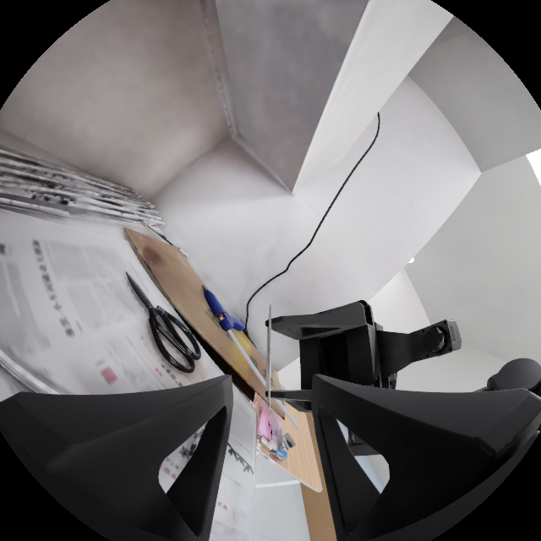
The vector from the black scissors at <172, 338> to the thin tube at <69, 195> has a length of 0.238 metres.
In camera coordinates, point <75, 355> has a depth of 0.114 metres.
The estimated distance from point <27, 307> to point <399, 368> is 0.303 metres.
